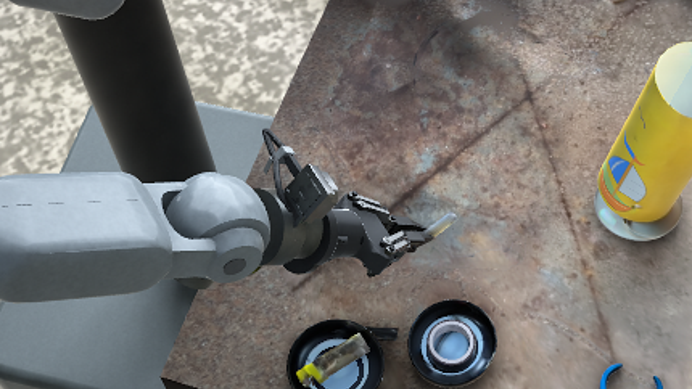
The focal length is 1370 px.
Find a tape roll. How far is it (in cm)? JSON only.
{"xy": [467, 328], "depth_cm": 150.3}
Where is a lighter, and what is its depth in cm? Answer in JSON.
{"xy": [332, 360], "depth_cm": 149.3}
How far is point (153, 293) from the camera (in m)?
2.199
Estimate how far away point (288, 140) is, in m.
1.657
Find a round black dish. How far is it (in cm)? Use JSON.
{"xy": [481, 331], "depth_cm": 150.9}
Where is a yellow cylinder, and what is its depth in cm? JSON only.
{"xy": [654, 151], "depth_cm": 141.8}
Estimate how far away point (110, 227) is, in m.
1.167
